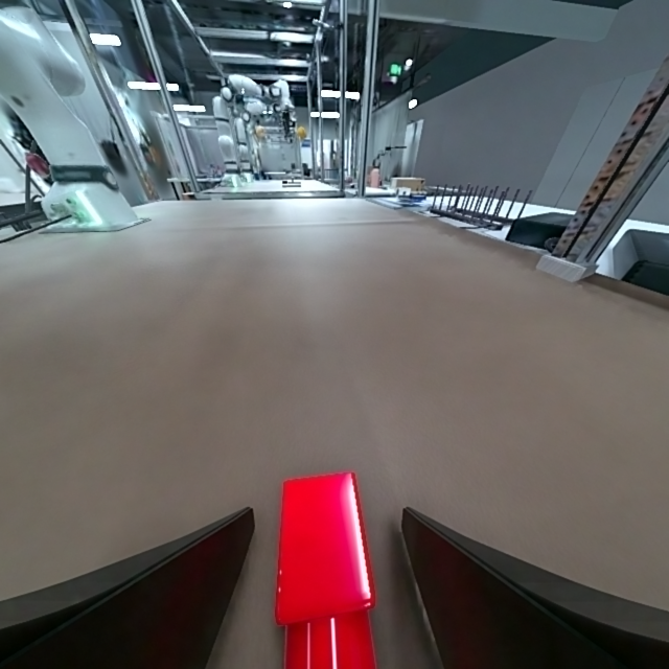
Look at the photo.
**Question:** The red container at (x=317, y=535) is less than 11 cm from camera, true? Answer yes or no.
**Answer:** Yes

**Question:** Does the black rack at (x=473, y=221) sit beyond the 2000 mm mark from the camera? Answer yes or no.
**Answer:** No

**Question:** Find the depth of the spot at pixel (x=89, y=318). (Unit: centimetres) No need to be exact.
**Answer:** ~24 cm

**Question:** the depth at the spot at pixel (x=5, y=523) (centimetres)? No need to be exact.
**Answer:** ~10 cm

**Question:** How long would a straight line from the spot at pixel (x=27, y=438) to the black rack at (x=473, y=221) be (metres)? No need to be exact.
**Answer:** ~0.95 m

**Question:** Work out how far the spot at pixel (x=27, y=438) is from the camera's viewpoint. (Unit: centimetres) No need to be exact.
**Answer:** ~13 cm

